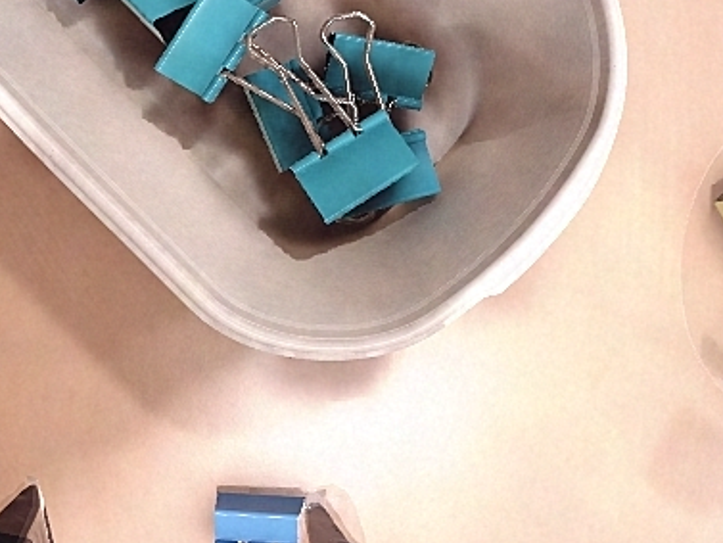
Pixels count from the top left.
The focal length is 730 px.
Looking at this photo, is the spot at (336, 323) or the blue binder clip at (282, 515) farther from where the picture was taken? The blue binder clip at (282, 515)
Looking at this photo, is the spot at (340, 304) or the spot at (250, 499) farther from where the picture was taken? The spot at (250, 499)
Along the viewing direction, how far away is the spot at (668, 457)? Around 0.216 m
Along the viewing direction, how far away is the spot at (614, 509)? Around 0.216 m
how far is the spot at (614, 509) from the spot at (708, 448) in real life Around 0.037 m
Tell me how far into the scene the spot at (643, 114) sits, measured from the camera. Around 0.201 m
